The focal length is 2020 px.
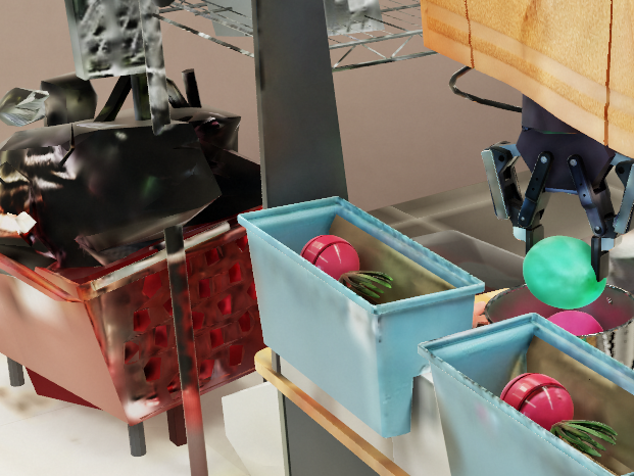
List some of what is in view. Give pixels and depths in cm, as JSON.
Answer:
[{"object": "red toy", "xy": [558, 411], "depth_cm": 139.1}, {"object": "green rounded toy", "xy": [552, 274], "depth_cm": 159.8}]

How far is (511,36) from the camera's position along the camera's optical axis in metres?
1.388

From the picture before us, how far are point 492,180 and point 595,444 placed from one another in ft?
1.122

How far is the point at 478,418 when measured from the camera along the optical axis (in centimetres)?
141.1

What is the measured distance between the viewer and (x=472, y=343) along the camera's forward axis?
1475 mm

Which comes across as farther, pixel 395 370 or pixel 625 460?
pixel 395 370

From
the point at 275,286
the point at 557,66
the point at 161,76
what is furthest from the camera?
the point at 161,76

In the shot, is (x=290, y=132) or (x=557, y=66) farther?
(x=290, y=132)

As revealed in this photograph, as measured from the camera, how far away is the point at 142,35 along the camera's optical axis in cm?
274.9

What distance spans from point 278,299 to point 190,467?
1279mm

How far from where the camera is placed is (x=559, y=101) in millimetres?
1334

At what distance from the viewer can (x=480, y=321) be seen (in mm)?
1806

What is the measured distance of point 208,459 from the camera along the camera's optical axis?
119.13 inches

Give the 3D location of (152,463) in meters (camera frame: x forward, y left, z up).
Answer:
(3.027, 0.247, -0.338)

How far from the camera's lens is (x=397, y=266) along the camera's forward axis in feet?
5.506

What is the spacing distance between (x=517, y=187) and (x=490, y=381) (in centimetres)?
22.1

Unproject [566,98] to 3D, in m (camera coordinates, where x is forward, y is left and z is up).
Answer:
(1.326, -0.164, 0.092)

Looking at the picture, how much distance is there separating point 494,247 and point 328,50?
0.912 meters
